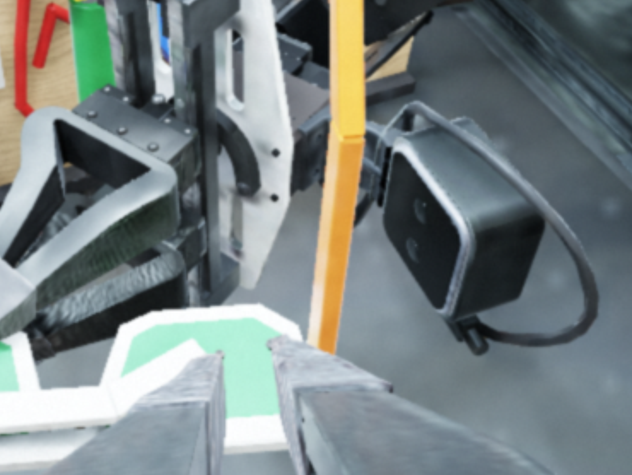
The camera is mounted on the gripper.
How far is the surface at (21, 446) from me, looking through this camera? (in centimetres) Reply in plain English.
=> The surface at (21, 446) sits about 20.5 centimetres away.
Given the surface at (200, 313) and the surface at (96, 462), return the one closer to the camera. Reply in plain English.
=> It looks like the surface at (96, 462) is nearer.
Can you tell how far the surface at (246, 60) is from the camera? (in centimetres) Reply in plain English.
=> Roughly 24.4 centimetres from the viewpoint.
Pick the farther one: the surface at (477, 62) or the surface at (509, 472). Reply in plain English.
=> The surface at (477, 62) is the more distant one.
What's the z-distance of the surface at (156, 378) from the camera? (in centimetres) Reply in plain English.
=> I'd estimate 21.0 centimetres.
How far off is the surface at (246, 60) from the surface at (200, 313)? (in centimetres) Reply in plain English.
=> About 7.5 centimetres, straight-line.
